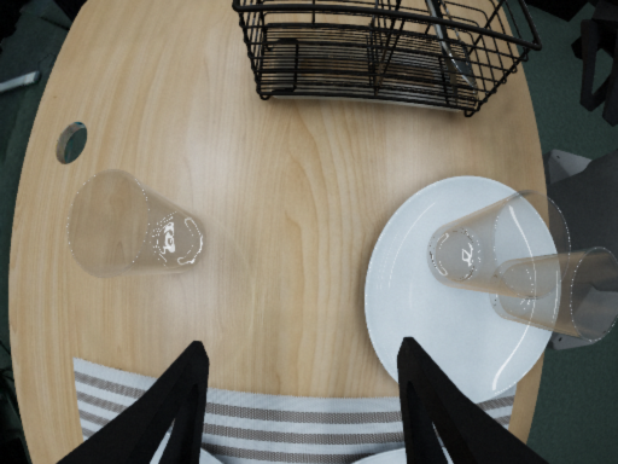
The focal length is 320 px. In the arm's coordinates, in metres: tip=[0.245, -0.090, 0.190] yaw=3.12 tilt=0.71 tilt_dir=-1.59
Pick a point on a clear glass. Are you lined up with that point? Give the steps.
Clear glass: pixel (111, 244)
Going straight down, the gripper lands at: (305, 305)
Gap right in the picture ≈ -0.137 m
Gap up in the picture ≈ 0.043 m
Picture right, in the arm's axes = (cos(yaw), sin(yaw)) = (cos(3.12), sin(3.12)) = (-1.000, 0.022)
Picture up, in the arm's axes = (-sin(yaw), cos(yaw)) = (-0.022, -1.000)
Move = gap right * picture right + gap up * picture up = -0.137 * (-1.000, 0.022) + 0.043 * (-0.022, -1.000) = (0.136, -0.046) m
Goal = tip + move = (0.245, -0.090) + (0.136, -0.046) = (0.381, -0.136) m
Length of the move = sqrt(0.136^2 + (-0.046)^2) = 0.144 m
Lined up (within 0.02 m)? 0.144 >= 0.02, so no
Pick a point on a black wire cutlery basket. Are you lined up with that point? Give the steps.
Black wire cutlery basket: pixel (307, 42)
Going straight down, the gripper lands at: (305, 305)
Gap right in the picture ≈ 0.001 m
Gap up in the picture ≈ 0.171 m
Picture right, in the arm's axes = (cos(yaw), sin(yaw)) = (cos(3.12), sin(3.12)) = (-1.000, 0.022)
Picture up, in the arm's axes = (-sin(yaw), cos(yaw)) = (-0.022, -1.000)
Move = gap right * picture right + gap up * picture up = 0.001 * (-1.000, 0.022) + 0.171 * (-0.022, -1.000) = (-0.005, -0.171) m
Goal = tip + move = (0.245, -0.090) + (-0.005, -0.171) = (0.240, -0.261) m
Length of the move = sqrt((-0.005)^2 + (-0.171)^2) = 0.171 m
Lined up (within 0.02 m)? 0.171 >= 0.02, so no
